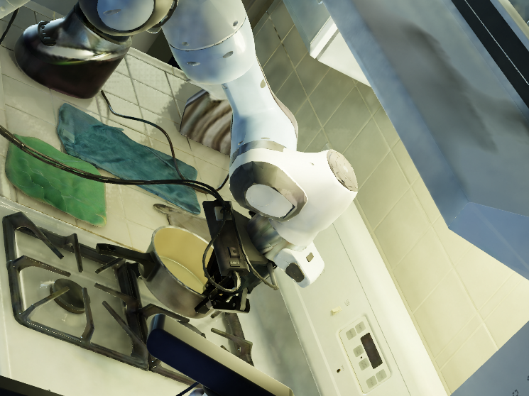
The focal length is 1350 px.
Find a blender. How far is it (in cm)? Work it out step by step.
Location: (52, 52)
Edge pixels: (27, 27), (110, 75)
Size in the image = √((110 − 27)² + (75 − 27)²) = 96 px
Physical size ≈ 18.4 cm
Distance = focal length × physical size / size in the image = 1350 × 18.4 / 96 = 258.7 cm
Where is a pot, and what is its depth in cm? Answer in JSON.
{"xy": [185, 277], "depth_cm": 221.0}
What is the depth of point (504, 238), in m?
1.478
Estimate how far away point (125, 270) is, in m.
2.252
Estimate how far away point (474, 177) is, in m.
1.504
